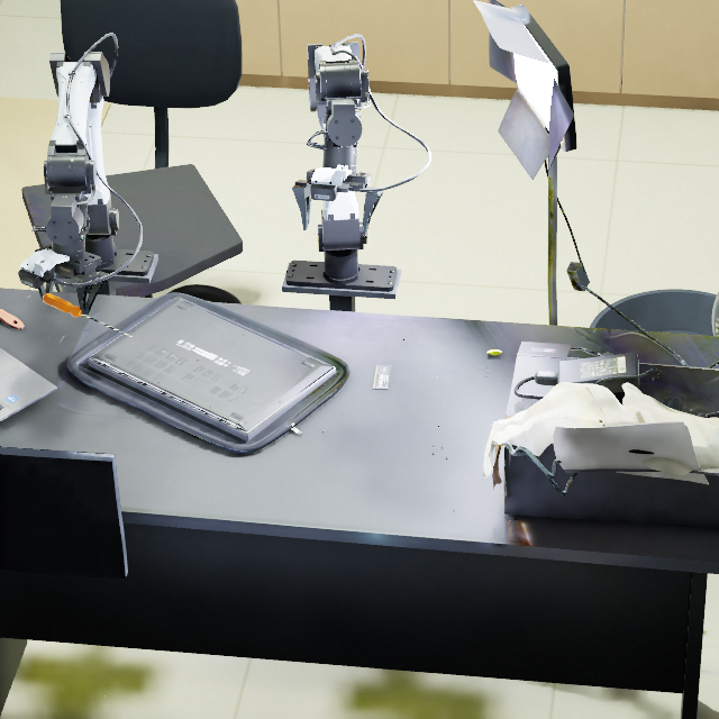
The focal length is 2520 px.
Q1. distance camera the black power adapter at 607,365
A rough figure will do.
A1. Around 409 centimetres

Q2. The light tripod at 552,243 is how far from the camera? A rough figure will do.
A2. Around 446 centimetres

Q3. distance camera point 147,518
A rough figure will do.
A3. Around 413 centimetres

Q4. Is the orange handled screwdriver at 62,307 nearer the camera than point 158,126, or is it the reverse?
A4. The orange handled screwdriver at 62,307

